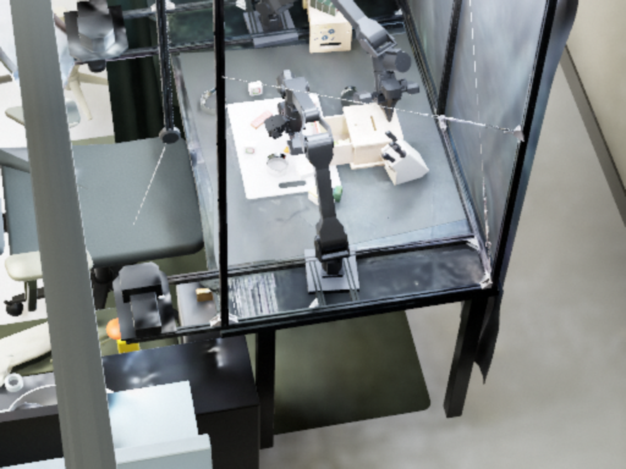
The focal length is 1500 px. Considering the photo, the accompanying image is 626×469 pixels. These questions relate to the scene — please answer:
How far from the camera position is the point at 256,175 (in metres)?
4.36

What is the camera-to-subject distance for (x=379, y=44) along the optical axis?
425.3 cm

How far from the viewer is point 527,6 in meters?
3.53

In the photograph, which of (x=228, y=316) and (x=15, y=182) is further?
(x=15, y=182)

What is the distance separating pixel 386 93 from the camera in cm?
424.6

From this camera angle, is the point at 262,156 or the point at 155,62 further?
the point at 155,62

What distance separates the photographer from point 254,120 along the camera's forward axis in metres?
4.47

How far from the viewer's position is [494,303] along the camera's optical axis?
168.28 inches

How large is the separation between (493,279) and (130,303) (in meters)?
0.99

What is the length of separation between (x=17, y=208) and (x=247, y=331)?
883 millimetres

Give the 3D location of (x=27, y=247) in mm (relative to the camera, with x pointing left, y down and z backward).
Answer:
(836, 38, -4399)

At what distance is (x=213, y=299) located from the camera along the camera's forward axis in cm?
423.3

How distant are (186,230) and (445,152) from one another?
0.80 m

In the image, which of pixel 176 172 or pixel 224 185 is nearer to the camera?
pixel 224 185

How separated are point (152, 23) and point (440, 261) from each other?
1.30 meters

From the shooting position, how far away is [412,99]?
455.7cm

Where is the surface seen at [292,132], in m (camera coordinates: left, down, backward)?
(0.058, -0.292, -4.301)
